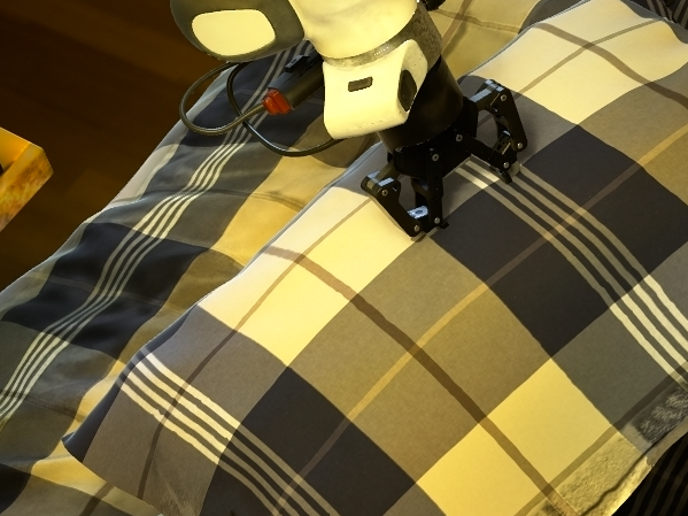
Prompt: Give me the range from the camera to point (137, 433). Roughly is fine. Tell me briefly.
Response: Point (137, 433) lies at roughly 233 centimetres from the camera.

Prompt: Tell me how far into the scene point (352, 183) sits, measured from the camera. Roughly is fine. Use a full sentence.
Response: The estimated depth of point (352, 183) from the camera is 236 centimetres.

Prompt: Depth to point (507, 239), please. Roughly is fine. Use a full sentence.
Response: The distance between the camera and point (507, 239) comes out to 224 centimetres.

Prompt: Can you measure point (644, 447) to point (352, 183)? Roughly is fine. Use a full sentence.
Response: In the real scene, point (644, 447) and point (352, 183) are separated by 35 centimetres, point to point.

